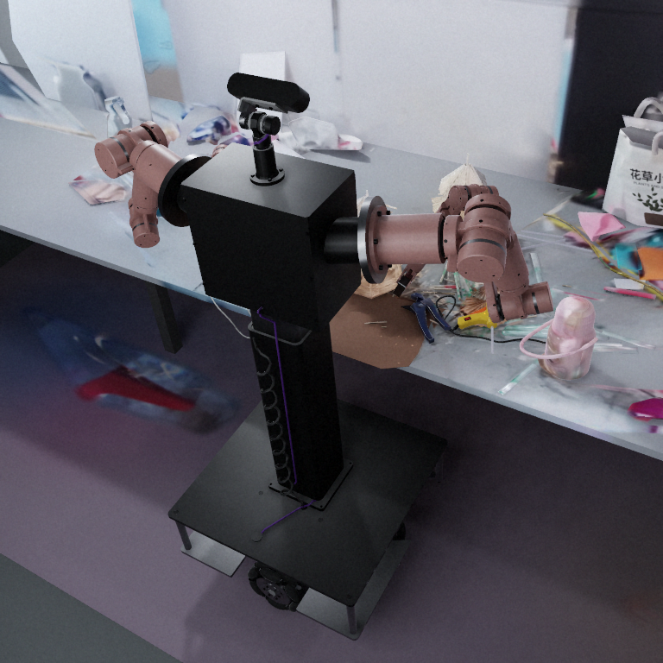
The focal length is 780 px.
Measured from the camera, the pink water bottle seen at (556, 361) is 1.91 m away.
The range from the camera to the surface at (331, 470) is 2.05 m.
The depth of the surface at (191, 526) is 2.04 m.
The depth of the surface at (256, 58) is 2.94 m.
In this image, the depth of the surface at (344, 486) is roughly 2.09 m.
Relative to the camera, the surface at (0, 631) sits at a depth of 2.21 m.
